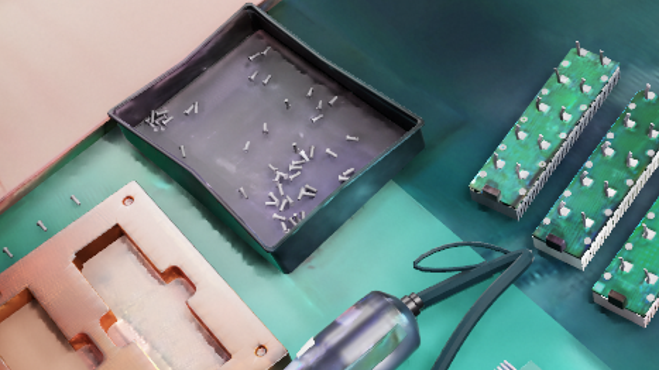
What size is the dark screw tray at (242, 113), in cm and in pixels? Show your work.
Real span ≈ 16.4 cm
Edges: (202, 204), (326, 59)
Apparent span = √((326 - 202)² + (204 - 59)²) = 191 px
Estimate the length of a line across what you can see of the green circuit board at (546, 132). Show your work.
Real span ≈ 4.7 cm
Edges: (522, 114), (569, 148)
Apparent span = √((569 - 522)² + (148 - 114)²) = 58 px
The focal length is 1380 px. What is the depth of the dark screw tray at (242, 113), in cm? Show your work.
Distance from the camera = focal length × real span / apparent span = 1380 × 16.4 / 191 = 118.5 cm
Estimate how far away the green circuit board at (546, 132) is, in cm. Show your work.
Distance from the camera = focal length × real span / apparent span = 1380 × 4.7 / 58 = 111.8 cm
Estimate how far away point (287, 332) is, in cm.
106.3
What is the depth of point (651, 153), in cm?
108.6
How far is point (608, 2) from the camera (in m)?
1.213
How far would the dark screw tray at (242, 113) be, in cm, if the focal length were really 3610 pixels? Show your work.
Distance from the camera = focal length × real span / apparent span = 3610 × 16.4 / 191 = 310.0 cm
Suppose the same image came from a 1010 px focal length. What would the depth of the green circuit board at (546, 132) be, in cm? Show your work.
Distance from the camera = focal length × real span / apparent span = 1010 × 4.7 / 58 = 81.8 cm
